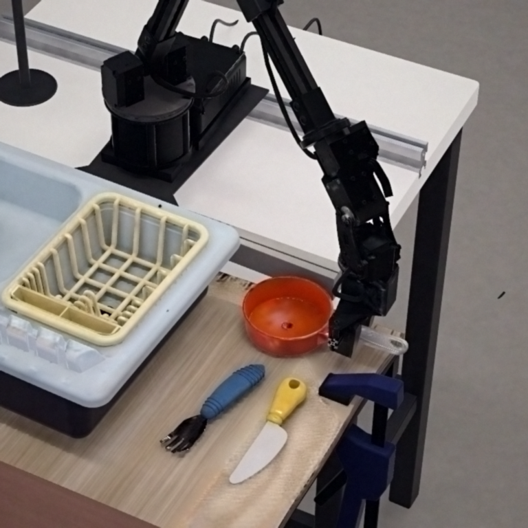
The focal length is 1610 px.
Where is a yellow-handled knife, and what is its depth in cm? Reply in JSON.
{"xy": [262, 448], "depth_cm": 148.9}
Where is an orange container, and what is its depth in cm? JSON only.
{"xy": [278, 328], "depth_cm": 160.9}
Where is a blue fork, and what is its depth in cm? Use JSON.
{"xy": [249, 376], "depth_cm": 154.3}
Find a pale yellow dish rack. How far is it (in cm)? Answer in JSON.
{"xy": [31, 304], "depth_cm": 153.3}
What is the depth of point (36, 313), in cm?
149.4
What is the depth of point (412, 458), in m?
2.333
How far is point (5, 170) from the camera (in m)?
1.684
